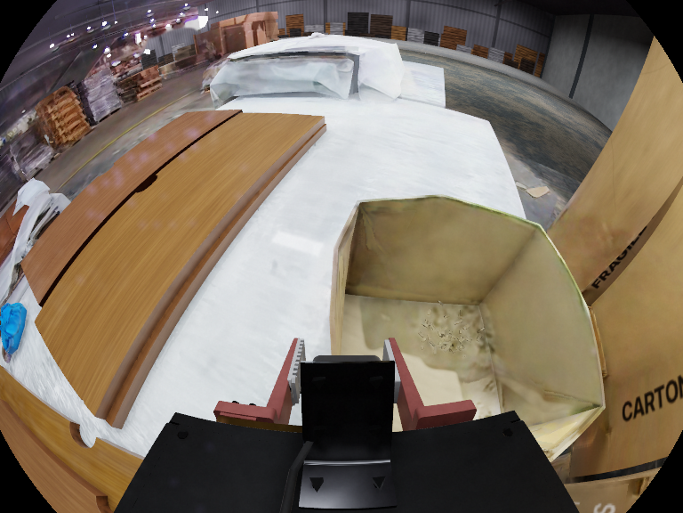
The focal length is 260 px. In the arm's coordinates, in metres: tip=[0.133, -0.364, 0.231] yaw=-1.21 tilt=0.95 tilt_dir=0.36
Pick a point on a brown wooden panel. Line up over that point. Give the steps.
Brown wooden panel: pixel (156, 260)
Going straight down, the gripper lands at: (342, 393)
Gap right in the picture ≈ -0.305 m
Gap up in the picture ≈ 0.169 m
Picture right, in the arm's axes = (cos(yaw), sin(yaw)) = (cos(-1.21), sin(-1.21)) = (0.353, -0.936)
Picture up, in the arm's axes = (-sin(yaw), cos(yaw)) = (0.936, 0.353)
Move = gap right * picture right + gap up * picture up = -0.305 * (0.353, -0.936) + 0.169 * (0.936, 0.353) = (0.051, 0.345) m
New position = tip + move = (0.133, -0.364) + (0.051, 0.345) = (0.184, -0.019) m
Distance to move = sqrt(0.051^2 + 0.345^2) = 0.349 m
Lined up already (within 0.02 m)? 0.349 >= 0.02, so no
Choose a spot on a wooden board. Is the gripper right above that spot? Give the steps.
Wooden board: pixel (122, 412)
Going straight down, the gripper lands at: (342, 393)
Gap right in the picture ≈ -0.308 m
Gap up in the picture ≈ -0.077 m
Picture right, in the arm's axes = (cos(yaw), sin(yaw)) = (cos(-1.21), sin(-1.21)) = (0.353, -0.936)
Picture up, in the arm's axes = (-sin(yaw), cos(yaw)) = (0.936, 0.353)
Move = gap right * picture right + gap up * picture up = -0.308 * (0.353, -0.936) + (-0.077) * (0.936, 0.353) = (-0.181, 0.261) m
New position = tip + move = (0.133, -0.364) + (-0.181, 0.261) = (-0.048, -0.103) m
Distance to move = sqrt((-0.181)^2 + 0.261^2) = 0.318 m
Lined up (within 0.02 m)? 0.318 >= 0.02, so no
